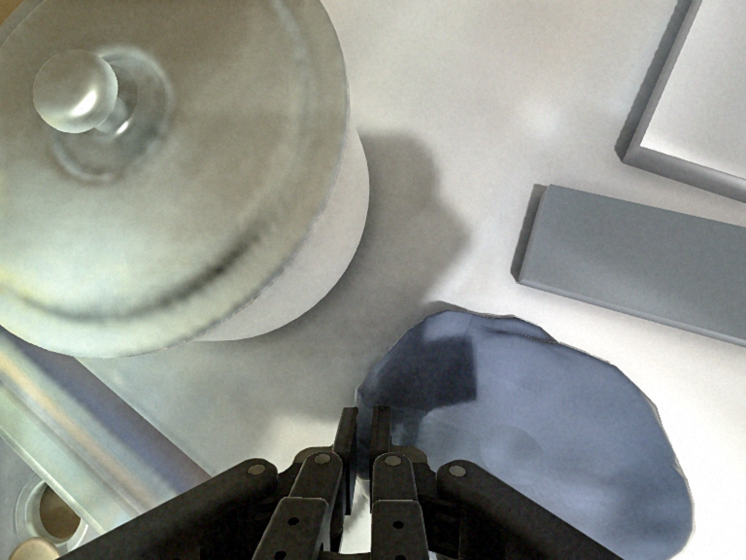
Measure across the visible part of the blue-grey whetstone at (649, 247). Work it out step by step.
True span ≈ 5.2 cm
Edge pixels: (631, 315), (661, 208)
Span in pixels = sqrt((661 - 631)^2 + (315 - 208)^2) = 111 px
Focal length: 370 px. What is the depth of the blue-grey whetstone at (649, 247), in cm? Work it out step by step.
Distance = focal length * true span / span in pixels = 370 * 5.2 / 111 = 17.3 cm
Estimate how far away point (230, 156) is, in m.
0.13
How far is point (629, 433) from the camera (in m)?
0.17
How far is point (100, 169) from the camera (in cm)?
13.6
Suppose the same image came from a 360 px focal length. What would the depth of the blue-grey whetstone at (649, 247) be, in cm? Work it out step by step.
Distance = focal length * true span / span in pixels = 360 * 5.2 / 111 = 16.9 cm
